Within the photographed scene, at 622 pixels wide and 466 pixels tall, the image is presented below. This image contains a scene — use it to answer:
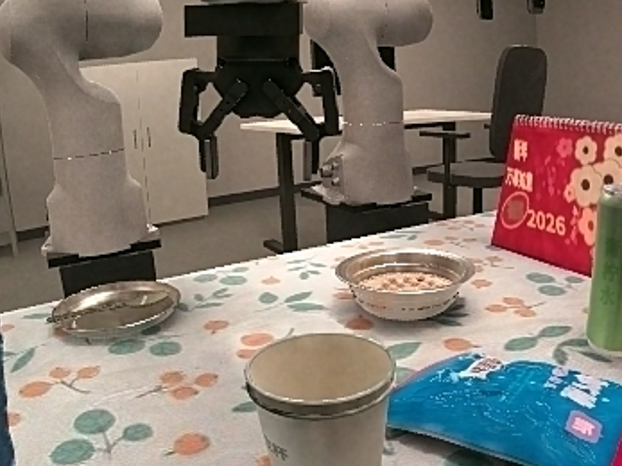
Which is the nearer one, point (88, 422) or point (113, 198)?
point (88, 422)

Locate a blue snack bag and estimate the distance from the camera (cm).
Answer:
[492,400], 32.4 cm

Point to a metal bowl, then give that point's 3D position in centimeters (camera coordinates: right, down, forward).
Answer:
[359, 267], at (5.0, 3.6, 58.3)

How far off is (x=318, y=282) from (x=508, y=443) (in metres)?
0.363

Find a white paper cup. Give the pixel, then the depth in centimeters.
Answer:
(323, 454), 24.4 centimeters

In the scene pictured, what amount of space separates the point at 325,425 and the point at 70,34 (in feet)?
2.220

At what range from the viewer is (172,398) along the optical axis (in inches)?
15.87

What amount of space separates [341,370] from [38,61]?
25.06 inches

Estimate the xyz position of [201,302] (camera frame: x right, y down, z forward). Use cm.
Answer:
(-11.6, 7.3, 59.6)

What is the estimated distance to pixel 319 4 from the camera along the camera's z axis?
88.4cm

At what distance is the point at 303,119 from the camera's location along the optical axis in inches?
19.76

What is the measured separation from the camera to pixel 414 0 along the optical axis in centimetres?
95.0

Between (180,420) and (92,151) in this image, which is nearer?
(180,420)

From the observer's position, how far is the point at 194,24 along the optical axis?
414 millimetres

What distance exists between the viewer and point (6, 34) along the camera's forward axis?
2.185ft

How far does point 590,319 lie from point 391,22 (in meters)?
0.673

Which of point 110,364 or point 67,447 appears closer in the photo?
point 67,447

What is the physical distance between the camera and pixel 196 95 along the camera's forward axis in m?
0.513

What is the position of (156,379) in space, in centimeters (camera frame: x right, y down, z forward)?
(-12.4, 11.6, 43.4)

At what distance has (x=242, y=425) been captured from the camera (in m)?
0.366

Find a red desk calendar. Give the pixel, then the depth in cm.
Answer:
[536, 196], 66.0 cm

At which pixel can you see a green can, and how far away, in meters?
(617, 207), 0.384 meters
